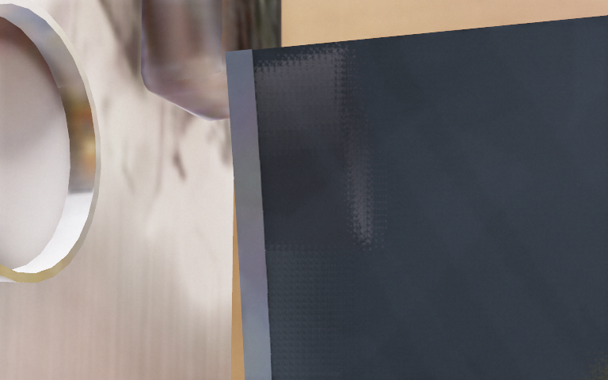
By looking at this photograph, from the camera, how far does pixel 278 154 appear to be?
2.939ft

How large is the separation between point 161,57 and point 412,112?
18.8 centimetres

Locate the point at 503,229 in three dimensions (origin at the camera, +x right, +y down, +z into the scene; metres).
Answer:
(0.103, 0.020, 0.861)

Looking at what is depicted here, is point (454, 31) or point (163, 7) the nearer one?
point (454, 31)

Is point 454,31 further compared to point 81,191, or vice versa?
point 454,31

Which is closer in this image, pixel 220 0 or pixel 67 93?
pixel 67 93

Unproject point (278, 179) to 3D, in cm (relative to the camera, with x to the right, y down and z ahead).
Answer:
(-1.4, -0.6, 89.6)

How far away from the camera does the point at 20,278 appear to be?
0.65 metres

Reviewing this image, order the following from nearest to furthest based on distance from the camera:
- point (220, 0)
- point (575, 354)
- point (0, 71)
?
1. point (0, 71)
2. point (575, 354)
3. point (220, 0)

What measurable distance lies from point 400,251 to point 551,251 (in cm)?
7.9

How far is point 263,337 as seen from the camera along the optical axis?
2.940 ft

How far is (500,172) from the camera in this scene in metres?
0.86

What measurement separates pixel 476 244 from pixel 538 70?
96 mm

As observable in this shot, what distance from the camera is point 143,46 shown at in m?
1.00

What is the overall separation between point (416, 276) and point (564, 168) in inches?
3.77

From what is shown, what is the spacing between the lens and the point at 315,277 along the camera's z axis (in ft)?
2.92

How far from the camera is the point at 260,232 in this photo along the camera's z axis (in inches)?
35.34

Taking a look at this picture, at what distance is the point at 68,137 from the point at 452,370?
0.863ft

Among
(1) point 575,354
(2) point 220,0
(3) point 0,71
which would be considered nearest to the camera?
(3) point 0,71

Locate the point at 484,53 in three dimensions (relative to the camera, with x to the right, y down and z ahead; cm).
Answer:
(9.4, -7.1, 86.2)

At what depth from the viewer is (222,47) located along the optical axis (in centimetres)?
98.0

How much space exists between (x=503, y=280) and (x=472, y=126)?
8.2cm

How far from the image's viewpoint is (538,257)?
33.66 inches
